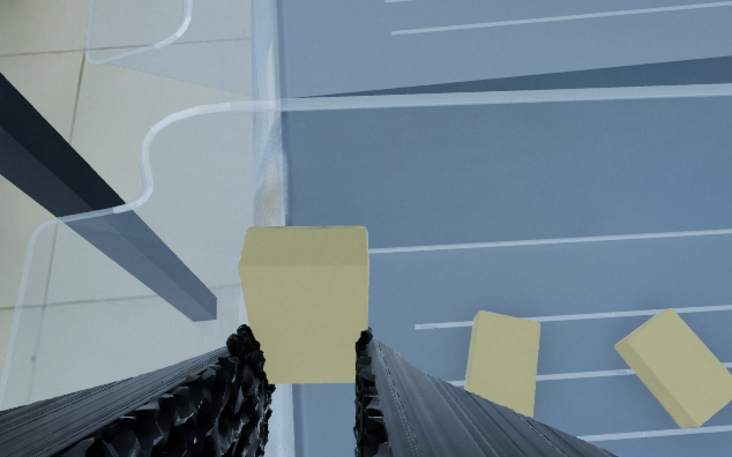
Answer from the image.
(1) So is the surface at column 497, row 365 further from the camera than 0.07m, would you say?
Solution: Yep.
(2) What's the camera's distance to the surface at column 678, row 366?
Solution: 0.170m.
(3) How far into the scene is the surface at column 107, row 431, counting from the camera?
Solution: 0.045m.
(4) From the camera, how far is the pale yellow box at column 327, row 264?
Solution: 0.083m.
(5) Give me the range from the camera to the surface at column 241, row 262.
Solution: 0.083m.
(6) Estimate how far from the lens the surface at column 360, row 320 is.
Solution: 0.090m.
